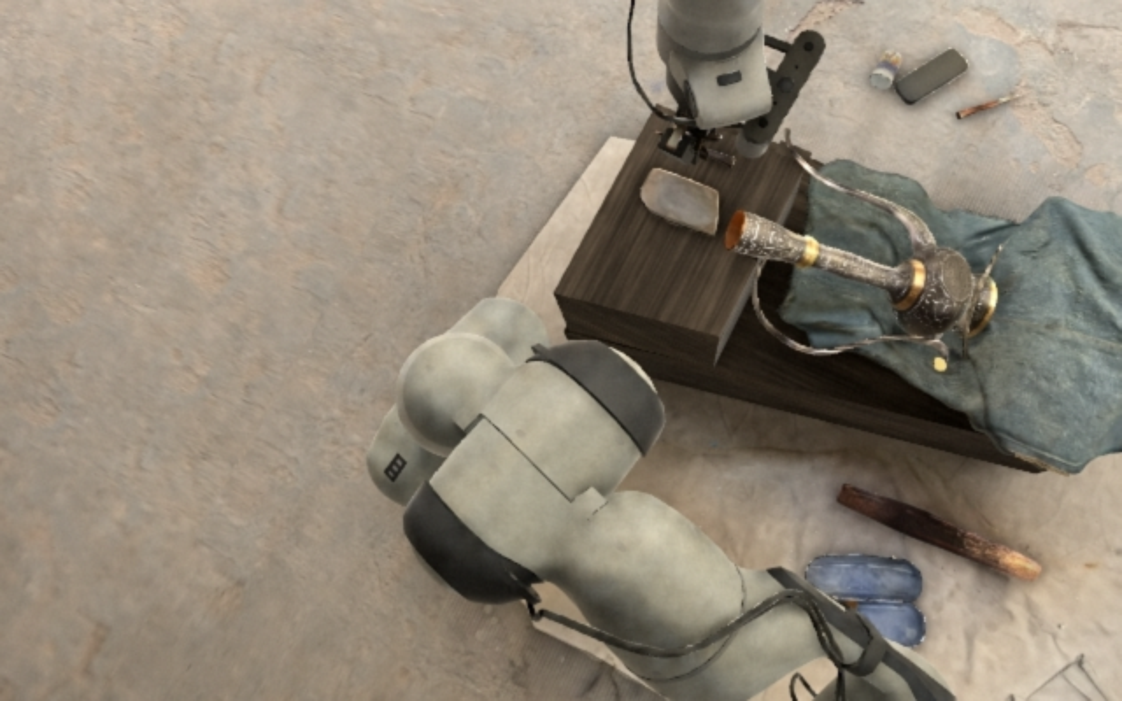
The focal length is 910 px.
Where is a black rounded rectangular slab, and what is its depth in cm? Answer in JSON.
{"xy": [930, 83], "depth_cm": 139.4}
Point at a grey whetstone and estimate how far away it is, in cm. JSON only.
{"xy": [672, 193], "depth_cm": 106.1}
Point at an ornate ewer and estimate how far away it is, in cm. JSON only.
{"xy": [944, 286], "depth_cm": 99.7}
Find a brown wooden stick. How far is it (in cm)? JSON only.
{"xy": [945, 540], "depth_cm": 121.5}
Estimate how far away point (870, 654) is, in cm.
71.7
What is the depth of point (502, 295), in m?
1.41
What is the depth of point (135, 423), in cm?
142.9
